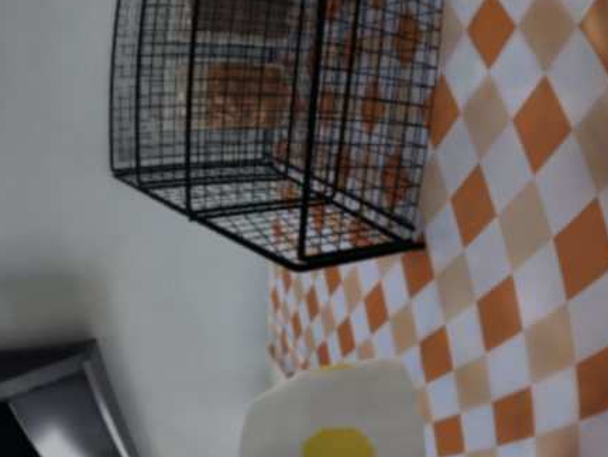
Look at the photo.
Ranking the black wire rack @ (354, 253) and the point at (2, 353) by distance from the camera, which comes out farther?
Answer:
I'd go with the point at (2, 353).
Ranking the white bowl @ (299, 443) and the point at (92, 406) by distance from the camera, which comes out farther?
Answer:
I'd go with the point at (92, 406).
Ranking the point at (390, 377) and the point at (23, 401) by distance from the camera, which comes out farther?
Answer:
I'd go with the point at (23, 401).
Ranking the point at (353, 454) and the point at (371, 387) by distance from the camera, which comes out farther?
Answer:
I'd go with the point at (371, 387).
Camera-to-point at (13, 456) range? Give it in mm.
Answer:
310 millimetres.
